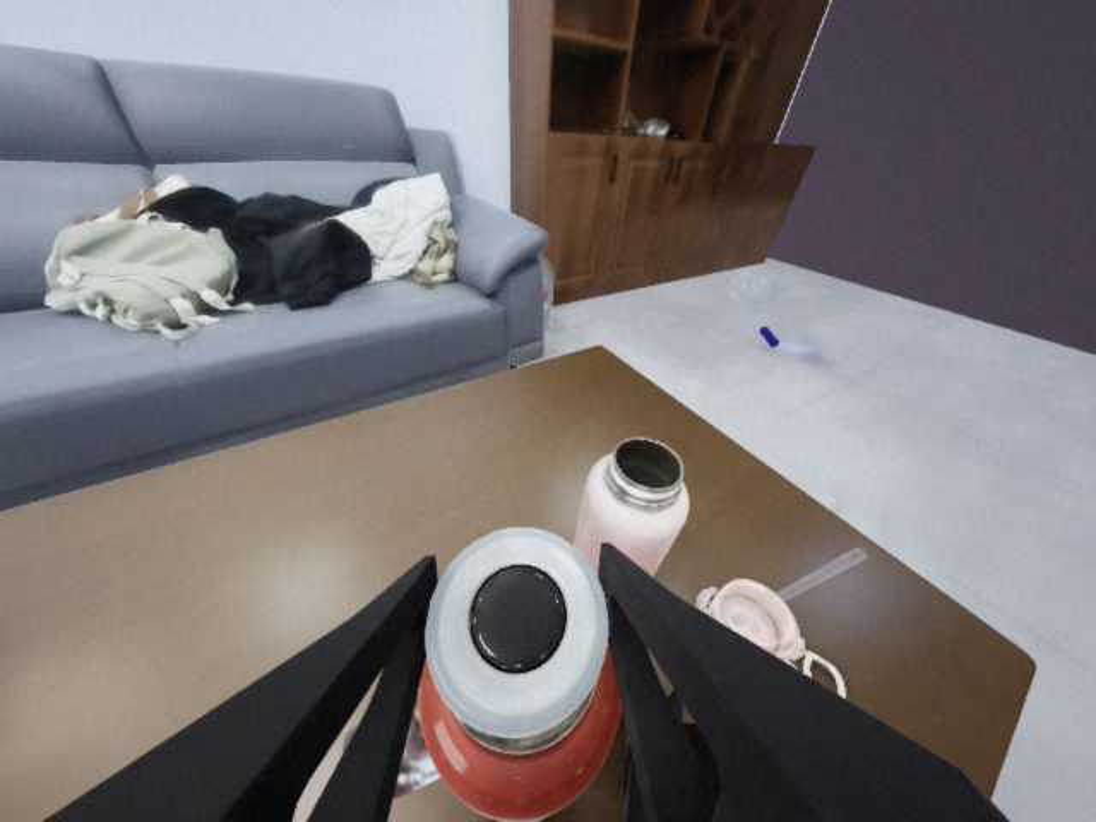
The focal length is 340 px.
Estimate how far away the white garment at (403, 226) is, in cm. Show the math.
Actual span: about 32.9 cm
Opposite edges: (370, 246), (450, 199)
Span in the image = sqrt((450 - 370)^2 + (246 - 199)^2) = 93 px
Depth = focal length * actual span / span in the image = 340 * 32.9 / 93 = 120.3 cm
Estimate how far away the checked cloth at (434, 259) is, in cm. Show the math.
Actual span: about 19.2 cm
Opposite edges: (434, 226), (434, 285)
Span in the image = 285 - 226 = 59 px
Depth = focal length * actual span / span in the image = 340 * 19.2 / 59 = 110.6 cm
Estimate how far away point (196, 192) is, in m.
0.933
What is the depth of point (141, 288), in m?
0.772
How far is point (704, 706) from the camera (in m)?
0.049
